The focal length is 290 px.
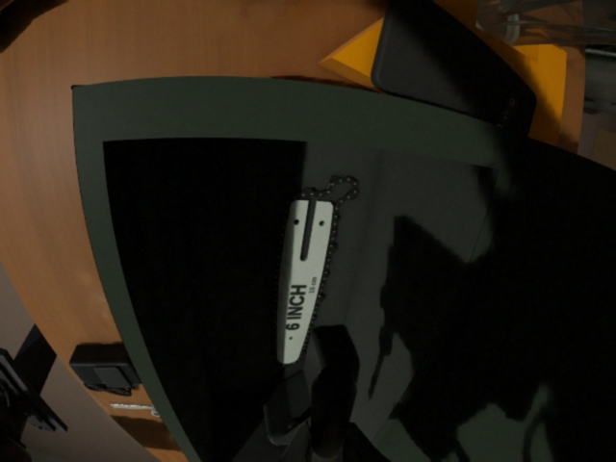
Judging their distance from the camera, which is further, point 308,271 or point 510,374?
point 308,271

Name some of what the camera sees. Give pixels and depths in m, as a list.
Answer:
- saw chain [332, 183]: 0.209 m
- chainsaw guide bar [299, 270]: 0.238 m

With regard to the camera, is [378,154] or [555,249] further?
[378,154]

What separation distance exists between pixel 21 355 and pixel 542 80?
0.803m

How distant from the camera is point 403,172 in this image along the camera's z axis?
181 mm

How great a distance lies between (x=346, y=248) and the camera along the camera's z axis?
242 millimetres

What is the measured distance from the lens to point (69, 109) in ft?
0.483

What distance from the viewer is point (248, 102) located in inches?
2.93

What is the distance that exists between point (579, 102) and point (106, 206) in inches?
19.22

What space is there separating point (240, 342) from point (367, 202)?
181 millimetres

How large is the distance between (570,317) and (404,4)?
185 millimetres

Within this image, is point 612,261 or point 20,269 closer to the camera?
point 612,261

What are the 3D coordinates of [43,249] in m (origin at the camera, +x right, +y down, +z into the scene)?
(-0.243, 0.017, 0.185)

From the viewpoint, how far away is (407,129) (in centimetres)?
8.8

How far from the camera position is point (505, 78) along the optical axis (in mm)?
159

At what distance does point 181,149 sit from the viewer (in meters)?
0.178

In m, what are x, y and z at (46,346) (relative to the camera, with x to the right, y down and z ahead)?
(-0.473, 0.208, 0.337)

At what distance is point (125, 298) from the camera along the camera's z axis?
93mm
